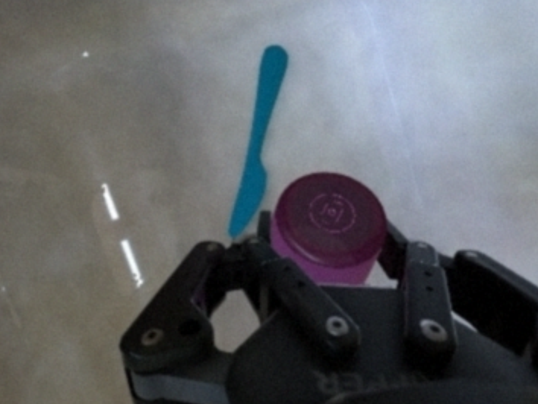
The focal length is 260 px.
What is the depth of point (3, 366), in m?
0.207
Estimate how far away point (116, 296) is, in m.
0.227
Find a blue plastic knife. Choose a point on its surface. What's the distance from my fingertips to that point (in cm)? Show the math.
Where the fingertips would meet: at (319, 223), depth ≈ 17.1 cm
Blue plastic knife: at (253, 181), depth ≈ 23.7 cm
Ahead = object depth − fingertip depth = 23.7 − 17.1 = 6.6 cm
Right of the fingertips ≈ -4.6 cm
Down from the fingertips ≈ -3.3 cm
Distance = √(ahead² + right² + down²) = √(6.6² + (-4.6)² + (-3.3)²) = 8.7 cm
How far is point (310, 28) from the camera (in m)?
0.242
